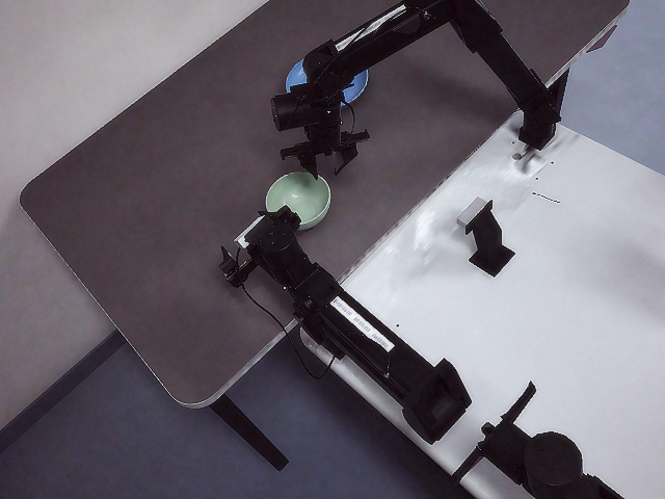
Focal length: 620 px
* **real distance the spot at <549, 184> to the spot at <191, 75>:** 0.92 metres
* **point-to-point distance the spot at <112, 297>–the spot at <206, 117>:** 0.50 metres
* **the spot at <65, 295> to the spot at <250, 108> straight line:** 0.79 metres
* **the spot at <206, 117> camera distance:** 1.49 metres
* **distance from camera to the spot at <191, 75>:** 1.58 metres
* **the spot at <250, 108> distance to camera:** 1.48 metres
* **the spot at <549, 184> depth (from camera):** 1.23 metres
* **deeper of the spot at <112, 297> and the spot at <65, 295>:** the spot at <65, 295>
